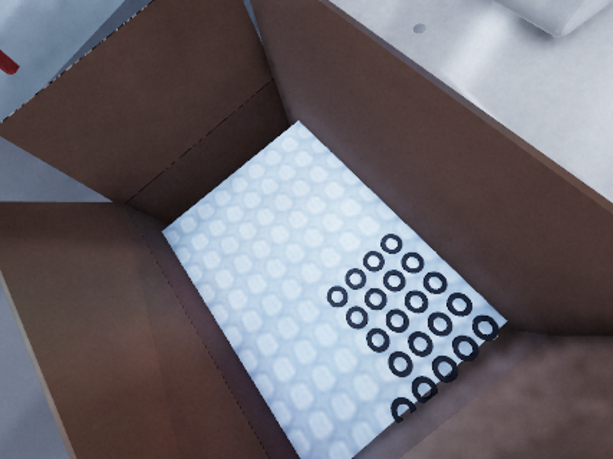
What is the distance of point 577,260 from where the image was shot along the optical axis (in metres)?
0.136

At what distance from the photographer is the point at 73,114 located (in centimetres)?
22.1

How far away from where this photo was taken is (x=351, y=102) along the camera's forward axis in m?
0.207

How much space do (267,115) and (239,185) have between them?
0.103 metres

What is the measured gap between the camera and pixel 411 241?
0.912 feet

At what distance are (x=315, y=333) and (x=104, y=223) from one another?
9.27 inches

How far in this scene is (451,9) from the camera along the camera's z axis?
25.8 centimetres

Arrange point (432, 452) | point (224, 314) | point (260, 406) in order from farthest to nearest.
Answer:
point (224, 314) → point (260, 406) → point (432, 452)

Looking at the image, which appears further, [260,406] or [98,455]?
[260,406]

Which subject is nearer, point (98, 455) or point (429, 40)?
point (98, 455)

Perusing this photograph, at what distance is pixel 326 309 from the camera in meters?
0.271

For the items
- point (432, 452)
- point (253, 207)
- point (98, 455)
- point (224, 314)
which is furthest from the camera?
point (253, 207)

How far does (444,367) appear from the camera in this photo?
242 millimetres

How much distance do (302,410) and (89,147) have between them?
1.061ft

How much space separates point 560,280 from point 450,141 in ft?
0.340

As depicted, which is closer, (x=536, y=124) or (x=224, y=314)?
(x=536, y=124)

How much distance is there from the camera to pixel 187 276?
301 mm

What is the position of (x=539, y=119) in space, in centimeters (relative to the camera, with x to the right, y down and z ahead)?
(18.6, -8.8, 21.3)

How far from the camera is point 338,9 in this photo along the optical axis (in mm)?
156

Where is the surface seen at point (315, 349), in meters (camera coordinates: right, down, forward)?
(0.008, 0.121, 0.262)

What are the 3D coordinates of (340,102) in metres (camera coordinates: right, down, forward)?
(0.028, -0.107, 0.219)

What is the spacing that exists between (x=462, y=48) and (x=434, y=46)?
2.5 centimetres

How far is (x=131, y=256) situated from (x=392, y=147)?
0.249 m
